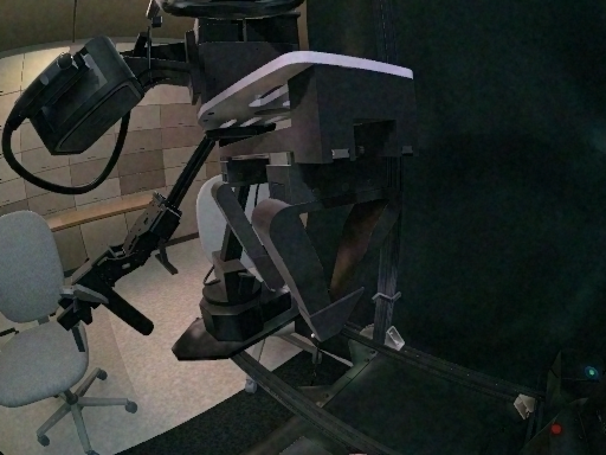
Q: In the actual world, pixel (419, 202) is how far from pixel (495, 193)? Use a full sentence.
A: The direct distance between pixel (419, 202) and pixel (495, 193) works out to 3.9 inches.
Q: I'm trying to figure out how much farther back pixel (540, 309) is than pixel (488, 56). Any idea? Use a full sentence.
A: Taking pixel (488, 56) as the reference, pixel (540, 309) is farther away by 1.4 inches.
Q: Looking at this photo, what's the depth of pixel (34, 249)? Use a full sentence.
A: Looking through the camera, pixel (34, 249) is about 29.5 inches away.
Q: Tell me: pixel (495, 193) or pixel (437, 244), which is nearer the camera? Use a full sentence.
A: Of pixel (437, 244) and pixel (495, 193), the one nearer the lens is pixel (495, 193).
